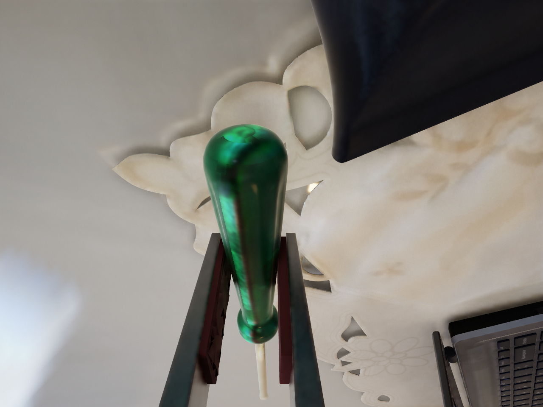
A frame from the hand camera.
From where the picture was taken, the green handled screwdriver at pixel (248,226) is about 80 millimetres away.
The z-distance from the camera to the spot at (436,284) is 212 millimetres.
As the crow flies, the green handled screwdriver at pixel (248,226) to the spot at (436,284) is 192 millimetres.
